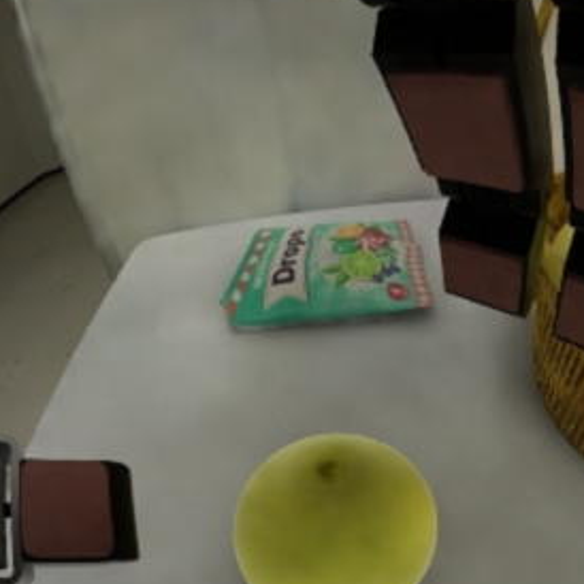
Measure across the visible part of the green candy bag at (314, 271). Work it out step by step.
Physical size ≈ 15.0 cm
Edge pixels: (232, 279), (423, 262)
Size in the image = √((423 − 232)² + (279 − 262)²) = 192 px
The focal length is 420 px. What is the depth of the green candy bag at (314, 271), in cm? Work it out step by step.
Depth = focal length × physical size ÷ size in the image = 420 × 15.0 ÷ 192 = 32.8 cm
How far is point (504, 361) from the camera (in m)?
0.23
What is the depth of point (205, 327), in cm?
31.4
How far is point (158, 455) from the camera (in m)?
0.23
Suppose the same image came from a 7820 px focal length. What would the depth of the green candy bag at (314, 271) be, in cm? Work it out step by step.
Depth = focal length × physical size ÷ size in the image = 7820 × 15.0 ÷ 192 = 610.9 cm
